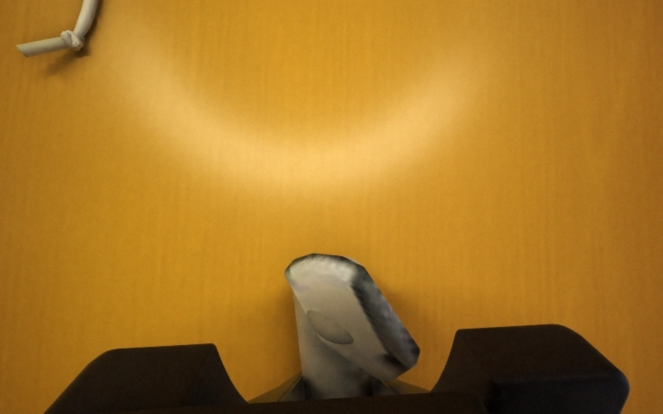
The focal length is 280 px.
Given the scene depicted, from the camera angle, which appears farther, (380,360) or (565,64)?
(565,64)

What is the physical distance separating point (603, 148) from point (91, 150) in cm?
30.4

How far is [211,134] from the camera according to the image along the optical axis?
167 mm

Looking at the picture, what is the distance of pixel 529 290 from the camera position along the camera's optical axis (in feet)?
0.538

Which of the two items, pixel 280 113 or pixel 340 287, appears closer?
pixel 340 287

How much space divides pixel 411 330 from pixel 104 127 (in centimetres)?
21.4

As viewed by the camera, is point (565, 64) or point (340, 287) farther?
point (565, 64)

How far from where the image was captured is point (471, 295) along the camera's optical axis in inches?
6.42

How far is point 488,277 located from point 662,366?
111mm

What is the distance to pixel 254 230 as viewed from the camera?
0.164 meters

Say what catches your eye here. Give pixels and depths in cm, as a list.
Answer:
- handheld controller (344, 327): 9.4 cm
- white rope (81, 25): 16.4 cm

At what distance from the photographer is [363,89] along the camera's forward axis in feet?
0.561

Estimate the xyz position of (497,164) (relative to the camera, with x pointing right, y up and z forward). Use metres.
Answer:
(0.099, 0.025, 0.169)

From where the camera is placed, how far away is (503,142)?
17.0 cm

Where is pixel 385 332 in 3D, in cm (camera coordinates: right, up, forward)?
(1.6, -3.7, 8.4)

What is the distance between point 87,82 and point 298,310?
182 mm

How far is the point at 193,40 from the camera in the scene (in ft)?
0.562

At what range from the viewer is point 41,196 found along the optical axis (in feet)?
0.535
